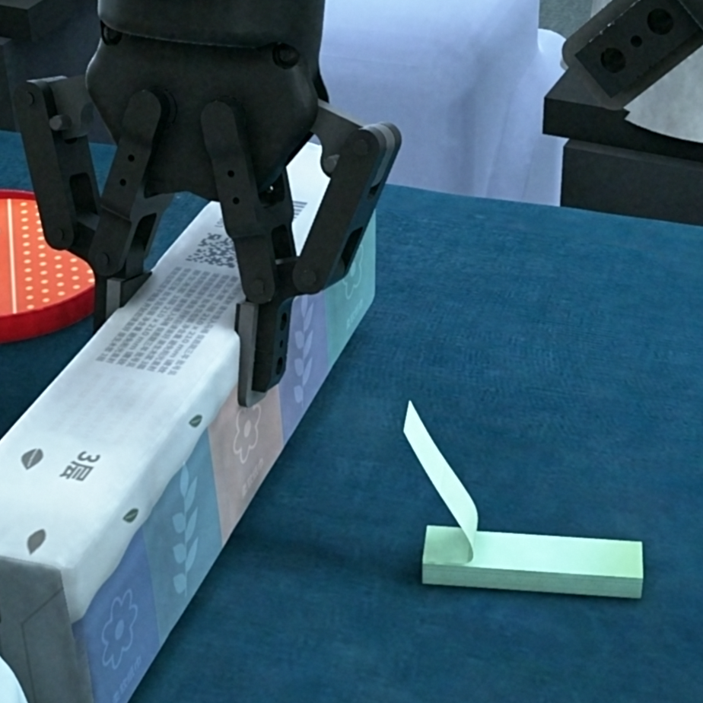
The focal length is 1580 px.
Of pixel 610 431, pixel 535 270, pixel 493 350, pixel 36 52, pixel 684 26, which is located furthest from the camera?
pixel 36 52

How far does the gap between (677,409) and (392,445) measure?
0.386 feet

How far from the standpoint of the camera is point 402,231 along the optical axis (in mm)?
766

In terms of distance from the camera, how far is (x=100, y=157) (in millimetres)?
838

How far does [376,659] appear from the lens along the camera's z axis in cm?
53.0

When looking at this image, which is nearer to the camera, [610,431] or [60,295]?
[610,431]

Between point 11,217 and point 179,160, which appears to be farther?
point 11,217

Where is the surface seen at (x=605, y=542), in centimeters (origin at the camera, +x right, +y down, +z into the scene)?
(9.0, 6.8, 56.0)

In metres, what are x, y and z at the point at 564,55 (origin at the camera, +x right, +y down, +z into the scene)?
(0.053, -0.074, 0.393)

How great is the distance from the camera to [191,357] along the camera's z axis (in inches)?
20.76

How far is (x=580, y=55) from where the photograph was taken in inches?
15.11

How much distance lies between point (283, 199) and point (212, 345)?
57mm

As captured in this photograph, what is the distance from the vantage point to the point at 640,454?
61.8cm

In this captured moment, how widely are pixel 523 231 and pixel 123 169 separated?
0.916ft

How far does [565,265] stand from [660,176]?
0.392ft

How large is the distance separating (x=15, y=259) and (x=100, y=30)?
0.377 metres

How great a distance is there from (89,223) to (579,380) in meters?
0.221

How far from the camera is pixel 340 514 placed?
59.2cm

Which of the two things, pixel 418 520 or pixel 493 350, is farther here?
pixel 493 350

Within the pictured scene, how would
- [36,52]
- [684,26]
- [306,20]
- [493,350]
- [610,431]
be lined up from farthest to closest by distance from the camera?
1. [36,52]
2. [493,350]
3. [610,431]
4. [306,20]
5. [684,26]

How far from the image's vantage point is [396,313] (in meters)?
0.705

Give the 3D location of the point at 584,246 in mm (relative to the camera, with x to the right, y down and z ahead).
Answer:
(111, -50, 750)

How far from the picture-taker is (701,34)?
371 mm
